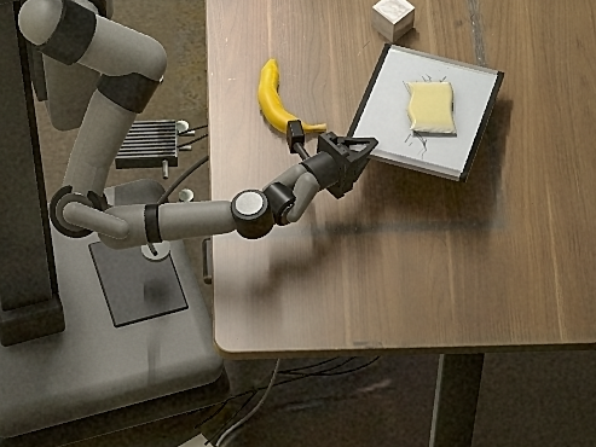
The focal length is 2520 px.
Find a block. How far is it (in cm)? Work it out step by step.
Position in the image: (392, 10)
Opposite edges: (378, 2), (407, 31)
Apparent size = sqrt((407 - 378)**2 + (31 - 2)**2) = 41 px
True size ~ 7.5 cm
Depth = focal length * true size / apparent size = 2520 * 7.5 / 41 = 461.0 cm
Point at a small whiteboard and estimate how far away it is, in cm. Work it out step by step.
Position in the image: (456, 151)
Opposite edges: (362, 96), (485, 128)
Apparent size = sqrt((485 - 362)**2 + (128 - 96)**2) = 127 px
True size ~ 21.4 cm
Depth = focal length * true size / apparent size = 2520 * 21.4 / 127 = 424.6 cm
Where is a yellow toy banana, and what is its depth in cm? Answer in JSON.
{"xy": [271, 80], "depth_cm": 433.1}
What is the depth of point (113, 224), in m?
4.05
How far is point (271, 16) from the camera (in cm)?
444.4
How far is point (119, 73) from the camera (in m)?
4.02
